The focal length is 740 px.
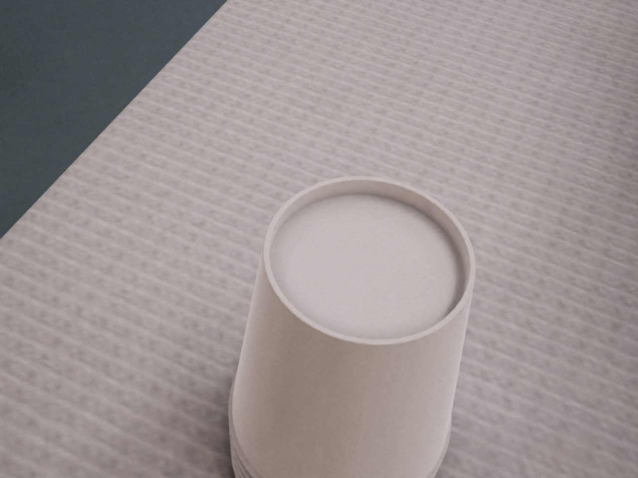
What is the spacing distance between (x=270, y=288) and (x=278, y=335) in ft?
0.04

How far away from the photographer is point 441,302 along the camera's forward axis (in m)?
0.18

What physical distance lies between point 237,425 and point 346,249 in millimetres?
76

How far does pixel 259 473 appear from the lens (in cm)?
22.6

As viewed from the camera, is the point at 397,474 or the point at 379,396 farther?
the point at 397,474

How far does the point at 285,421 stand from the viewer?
19.8 centimetres

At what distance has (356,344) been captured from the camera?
165mm

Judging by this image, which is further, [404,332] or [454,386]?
[454,386]

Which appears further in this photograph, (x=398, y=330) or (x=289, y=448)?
(x=289, y=448)

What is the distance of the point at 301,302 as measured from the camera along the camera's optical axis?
178mm

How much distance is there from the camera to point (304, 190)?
0.633ft

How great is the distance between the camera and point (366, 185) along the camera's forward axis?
19.9 cm

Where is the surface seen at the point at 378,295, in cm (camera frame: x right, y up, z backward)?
(1.4, -1.4, -18.1)

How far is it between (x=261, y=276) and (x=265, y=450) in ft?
0.20

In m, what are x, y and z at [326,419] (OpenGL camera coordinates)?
(0.002, -0.046, -0.188)

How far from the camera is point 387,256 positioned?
189mm
